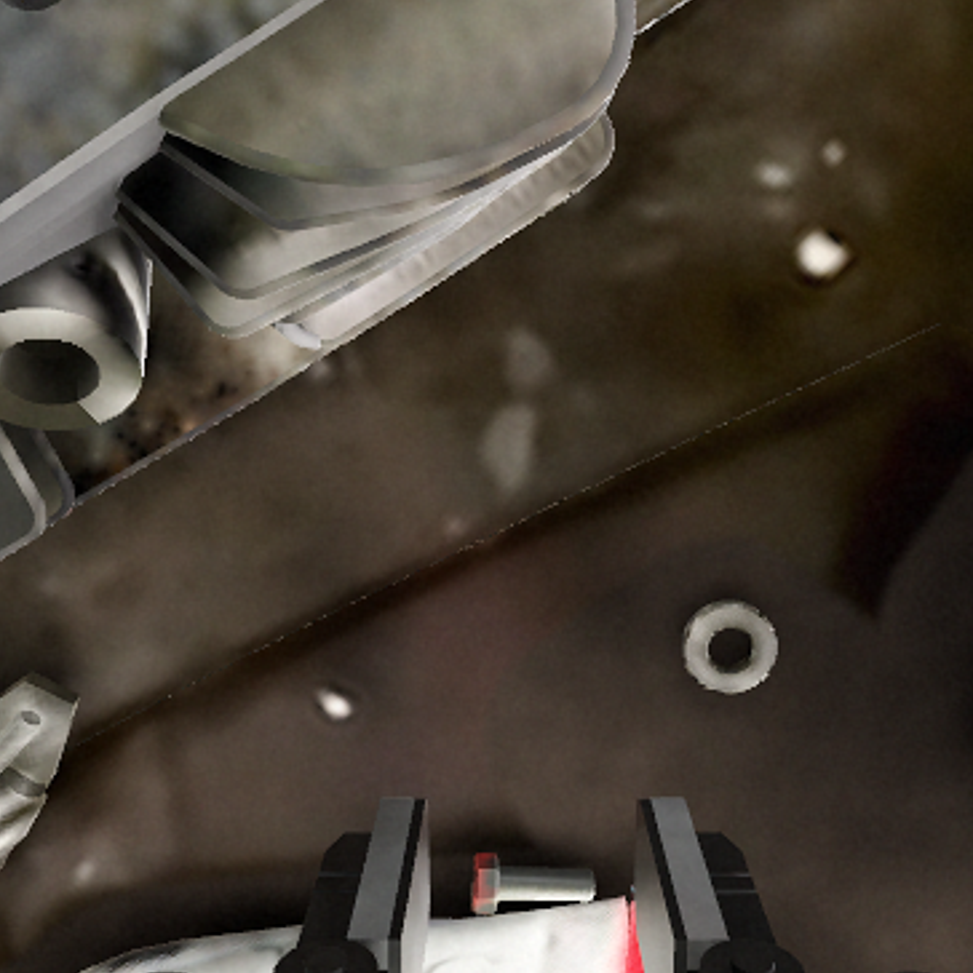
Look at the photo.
Left or right of the gripper: the small grey metal ring at x=701, y=626? right
The bolt at x=493, y=883, left or right of the fingertips, and how much in centimetres? Leave out the unit. Count left as positive. +0.6
What is the two-direction offset between the gripper axis and point x=875, y=183 in centimetres? Leave out the unit. Use signs: + is left and down. -5.3, -10.0
What's the forward offset of the bolt at x=493, y=883 from the fingertips along the tool axis in centimetres? Leave out the unit. 1.7
